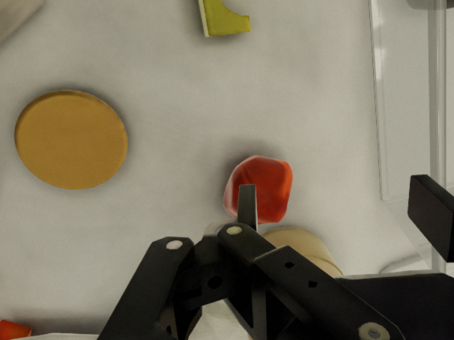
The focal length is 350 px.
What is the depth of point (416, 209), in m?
0.157
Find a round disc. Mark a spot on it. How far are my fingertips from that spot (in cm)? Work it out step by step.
Where the fingertips would meet: pixel (329, 192), depth ~ 17.0 cm
Round disc: pixel (91, 147), depth ~ 25.8 cm
Ahead = object depth - fingertip depth = 25.8 - 17.0 = 8.8 cm
Right of the fingertips ~ -15.9 cm
Down from the fingertips ~ -2.3 cm
Straight-line distance = sqrt(ahead**2 + right**2 + down**2) = sqrt(8.8**2 + (-15.9)**2 + (-2.3)**2) = 18.3 cm
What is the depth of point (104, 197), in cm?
28.9
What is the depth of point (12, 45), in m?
0.245
